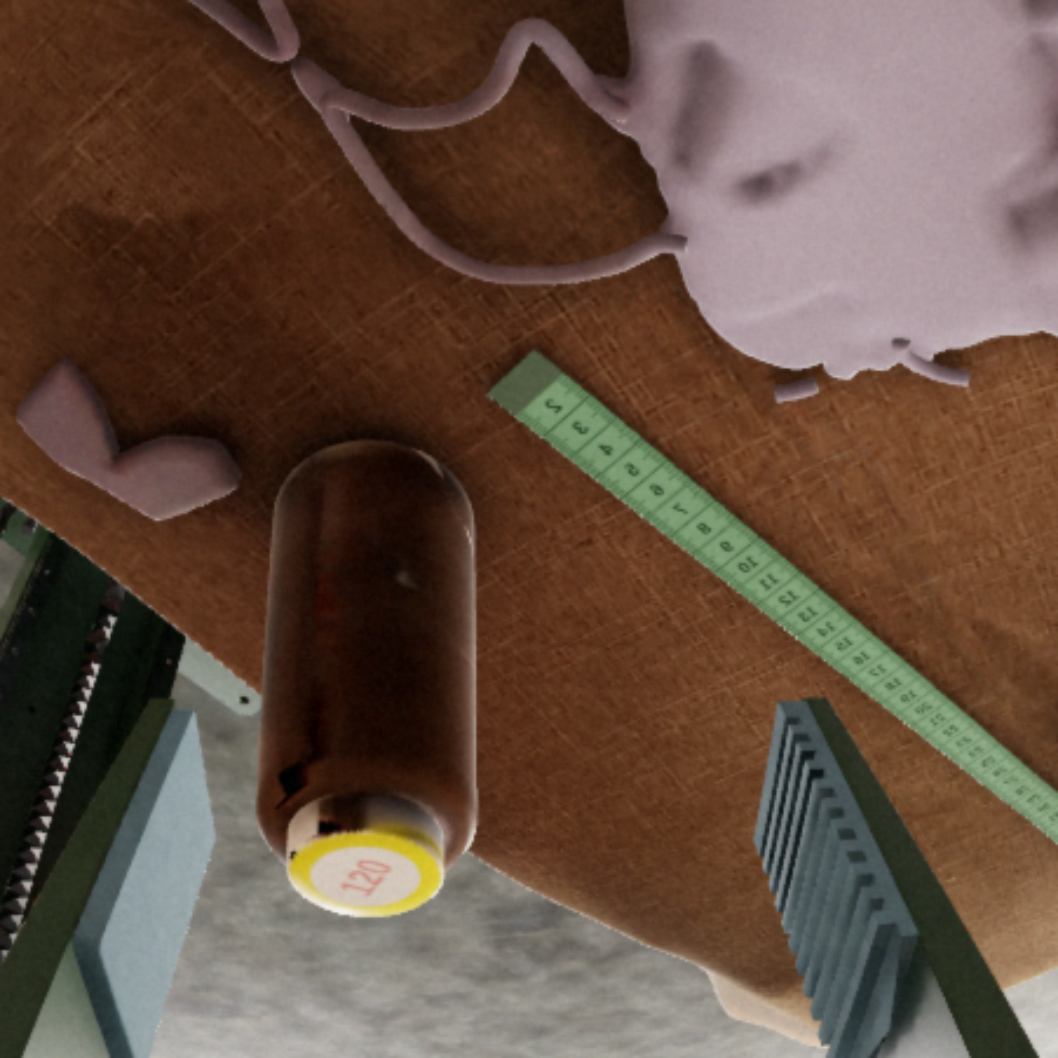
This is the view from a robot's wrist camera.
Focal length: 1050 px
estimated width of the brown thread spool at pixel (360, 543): 4.8 cm
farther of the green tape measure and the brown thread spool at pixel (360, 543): the green tape measure
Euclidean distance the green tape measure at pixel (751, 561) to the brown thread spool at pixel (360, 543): 12.3 cm
